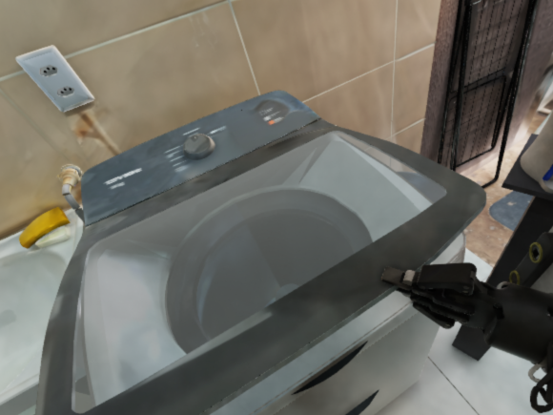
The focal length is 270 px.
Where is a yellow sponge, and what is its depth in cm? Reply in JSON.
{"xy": [39, 223], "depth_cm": 74.9}
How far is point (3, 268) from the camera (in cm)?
73.9
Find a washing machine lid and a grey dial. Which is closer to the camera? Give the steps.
Washing machine lid: pixel (266, 234), depth ~ 45.0 cm
Grey dial: pixel (194, 145), depth ~ 68.0 cm
Comparison: 45.0 < 68.0
Answer: washing machine lid
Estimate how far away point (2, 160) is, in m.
0.68
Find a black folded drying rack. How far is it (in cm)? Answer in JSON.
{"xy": [530, 22], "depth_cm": 130.0}
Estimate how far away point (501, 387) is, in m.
1.11
